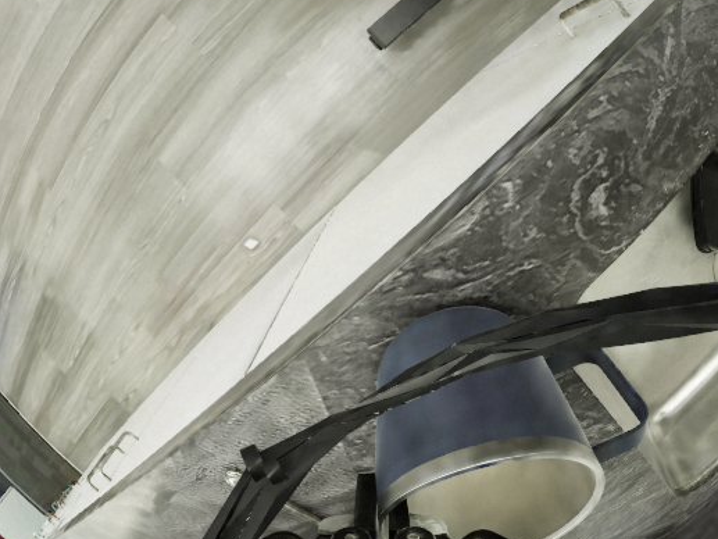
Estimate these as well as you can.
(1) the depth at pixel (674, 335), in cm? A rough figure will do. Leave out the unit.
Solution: 5
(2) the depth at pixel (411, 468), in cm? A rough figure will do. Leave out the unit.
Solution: 11
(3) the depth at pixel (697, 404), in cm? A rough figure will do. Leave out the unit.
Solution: 36
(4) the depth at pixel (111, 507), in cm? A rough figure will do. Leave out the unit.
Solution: 33
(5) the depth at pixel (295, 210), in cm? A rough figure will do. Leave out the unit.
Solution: 108
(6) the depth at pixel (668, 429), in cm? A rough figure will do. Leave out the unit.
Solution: 37
